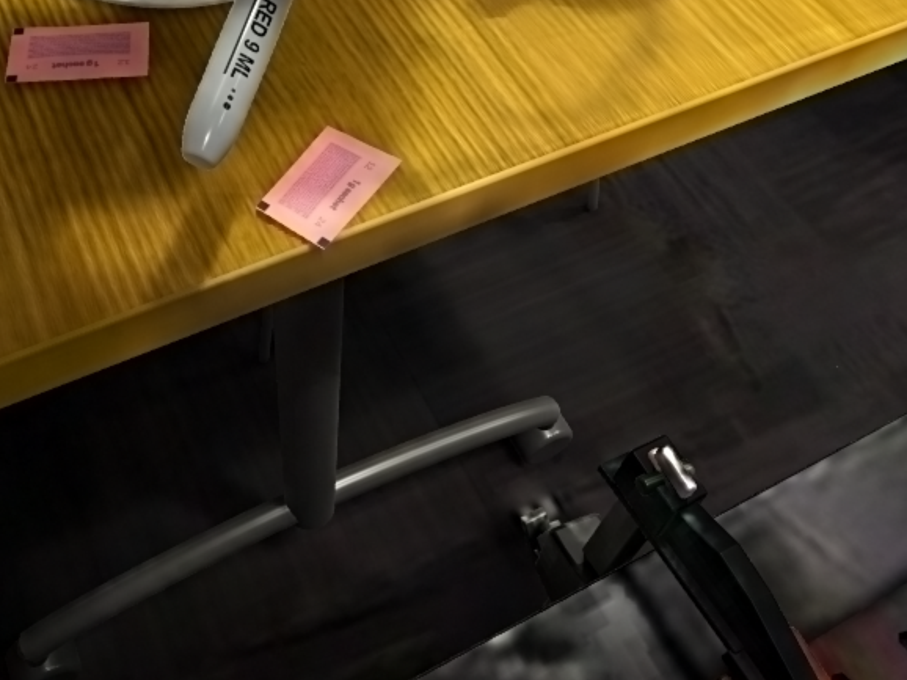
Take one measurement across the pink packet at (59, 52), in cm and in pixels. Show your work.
True size ≈ 6.1 cm
Edges: (9, 55), (148, 49)
Apparent size = √((148 − 9)² + (55 − 49)²) = 139 px
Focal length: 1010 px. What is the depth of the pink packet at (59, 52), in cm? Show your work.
Distance = focal length × true size ÷ apparent size = 1010 × 6.1 ÷ 139 = 44.3 cm
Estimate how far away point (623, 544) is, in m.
0.330
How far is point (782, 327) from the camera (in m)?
1.300
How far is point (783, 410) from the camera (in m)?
1.228
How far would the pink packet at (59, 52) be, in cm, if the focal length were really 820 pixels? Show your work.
Distance = focal length × true size ÷ apparent size = 820 × 6.1 ÷ 139 = 36.0 cm
